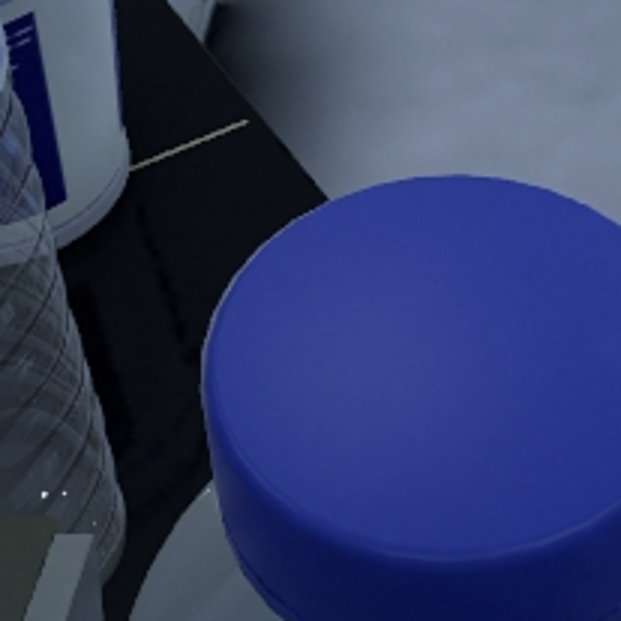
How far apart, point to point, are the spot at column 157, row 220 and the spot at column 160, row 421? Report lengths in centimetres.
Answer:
Around 6.8 cm
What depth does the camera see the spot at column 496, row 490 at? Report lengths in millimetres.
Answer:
Around 101 mm
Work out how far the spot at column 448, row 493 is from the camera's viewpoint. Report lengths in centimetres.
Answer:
Around 10.1 cm
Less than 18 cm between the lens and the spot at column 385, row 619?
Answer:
Yes
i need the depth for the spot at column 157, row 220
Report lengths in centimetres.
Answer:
Around 47.6 cm
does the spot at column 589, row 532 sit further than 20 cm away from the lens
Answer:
No
